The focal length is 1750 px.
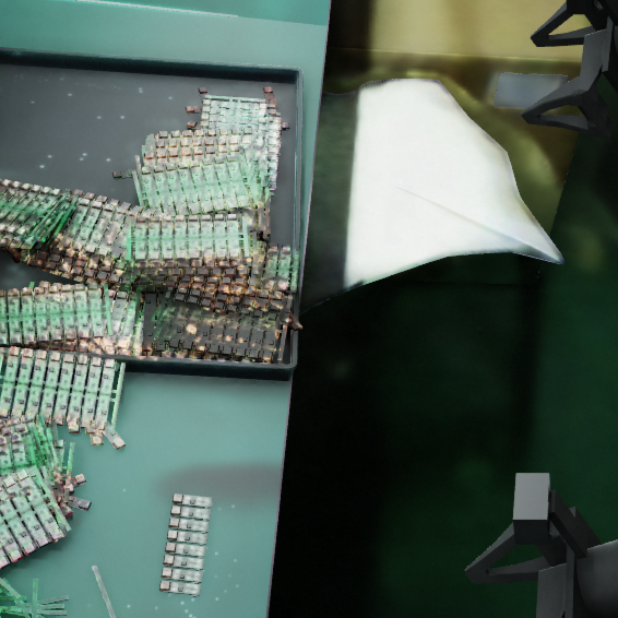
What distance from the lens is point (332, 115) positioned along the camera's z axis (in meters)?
2.21

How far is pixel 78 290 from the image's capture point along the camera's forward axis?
1.57m

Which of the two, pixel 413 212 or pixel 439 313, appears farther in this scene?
pixel 439 313

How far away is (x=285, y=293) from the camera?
1607 mm

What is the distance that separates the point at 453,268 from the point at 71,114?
1026 millimetres

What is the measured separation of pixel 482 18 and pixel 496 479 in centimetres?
64.2

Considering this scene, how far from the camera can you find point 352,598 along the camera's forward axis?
230.4 centimetres

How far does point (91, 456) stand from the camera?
58.34 inches

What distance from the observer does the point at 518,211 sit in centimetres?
213.9

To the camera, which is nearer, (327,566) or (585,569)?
(585,569)

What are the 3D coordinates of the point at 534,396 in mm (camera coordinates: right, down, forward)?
(330, 129, 2556)

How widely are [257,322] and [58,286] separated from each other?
0.19 m

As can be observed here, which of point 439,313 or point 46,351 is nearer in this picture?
point 46,351

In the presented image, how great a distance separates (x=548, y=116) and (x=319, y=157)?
1.936 feet

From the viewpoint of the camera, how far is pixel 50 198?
160.0 cm

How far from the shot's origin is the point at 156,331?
1553mm

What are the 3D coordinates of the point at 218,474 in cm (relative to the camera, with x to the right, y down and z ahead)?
(-7.6, 14.0, 148.0)

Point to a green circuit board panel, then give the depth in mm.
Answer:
(14, 525), 1408 mm
